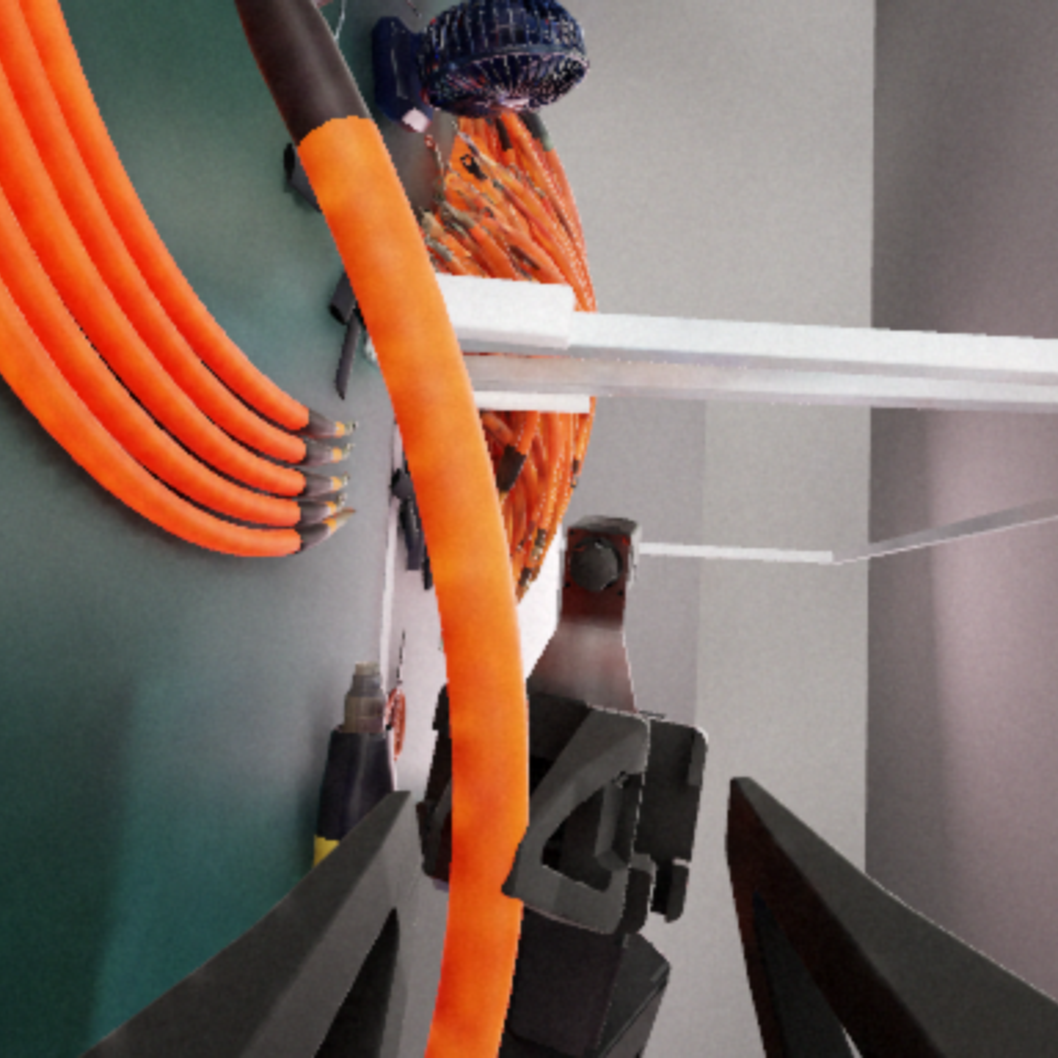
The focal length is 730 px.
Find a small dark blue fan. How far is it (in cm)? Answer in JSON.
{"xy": [472, 48], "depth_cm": 63.4}
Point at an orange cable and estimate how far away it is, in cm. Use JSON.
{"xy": [356, 188], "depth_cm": 15.5}
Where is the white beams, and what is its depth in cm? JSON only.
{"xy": [505, 323], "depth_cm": 65.9}
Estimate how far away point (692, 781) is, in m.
0.256
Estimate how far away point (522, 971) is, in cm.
38.5
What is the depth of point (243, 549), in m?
0.459
